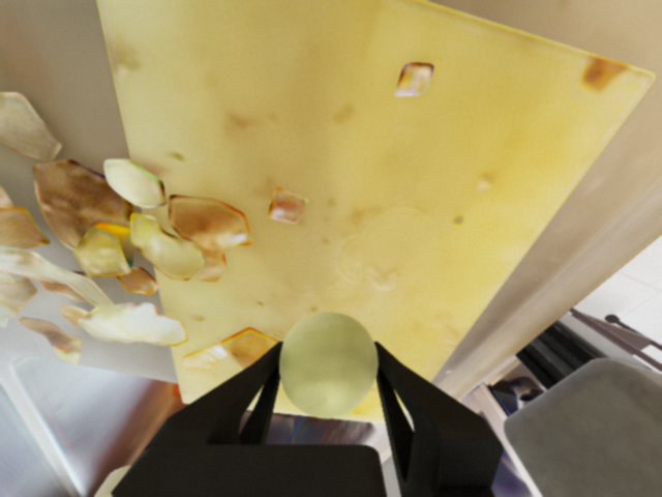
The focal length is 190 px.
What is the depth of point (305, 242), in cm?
14.3
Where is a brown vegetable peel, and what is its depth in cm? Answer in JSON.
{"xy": [184, 213], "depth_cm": 12.8}
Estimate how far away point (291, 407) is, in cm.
24.5
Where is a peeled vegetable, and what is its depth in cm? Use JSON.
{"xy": [323, 350], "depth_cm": 10.7}
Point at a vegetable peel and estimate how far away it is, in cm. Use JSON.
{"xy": [60, 337], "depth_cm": 19.9}
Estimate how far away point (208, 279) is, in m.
0.155
